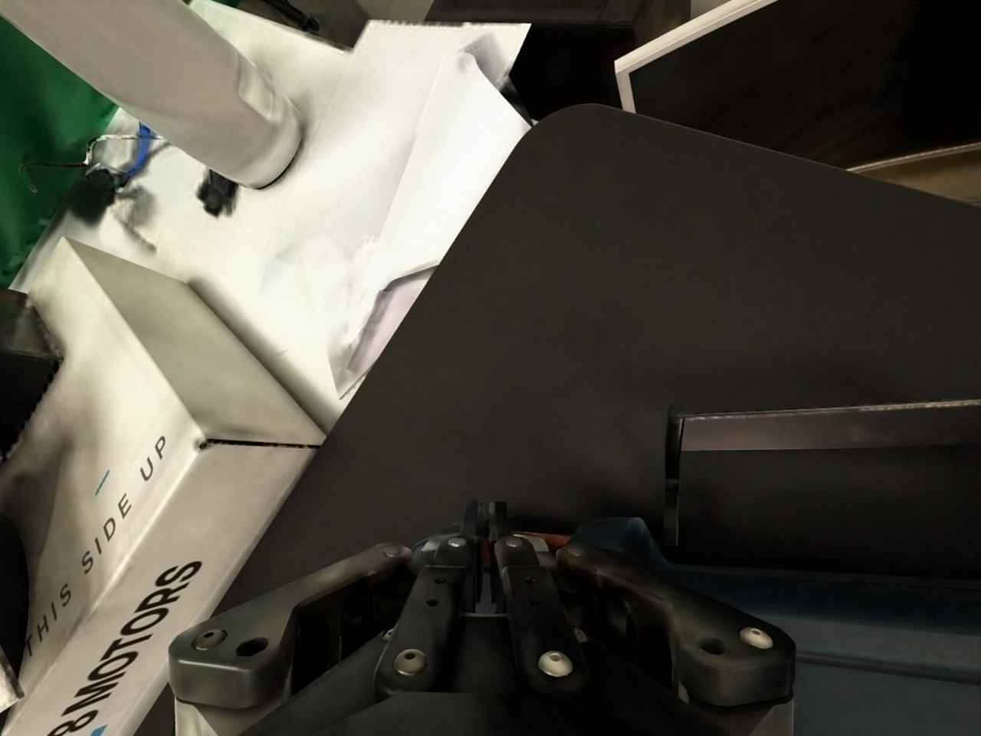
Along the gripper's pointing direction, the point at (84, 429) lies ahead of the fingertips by 13.6 centimeters.
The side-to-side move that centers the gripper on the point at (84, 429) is 29.4 centimeters to the left.
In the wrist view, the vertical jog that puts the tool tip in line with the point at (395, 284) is 13.1 centimeters up.
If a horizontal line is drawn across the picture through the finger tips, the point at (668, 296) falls above it.
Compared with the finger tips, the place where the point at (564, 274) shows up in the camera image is higher.
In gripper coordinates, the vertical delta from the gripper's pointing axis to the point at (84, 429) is 1.6 centimeters up.
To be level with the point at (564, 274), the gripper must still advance 10.6 centimeters.
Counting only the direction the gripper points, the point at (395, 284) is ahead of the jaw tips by 19.3 centimeters.
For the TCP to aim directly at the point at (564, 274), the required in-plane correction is 4.9 centimeters to the right and 12.2 centimeters up.
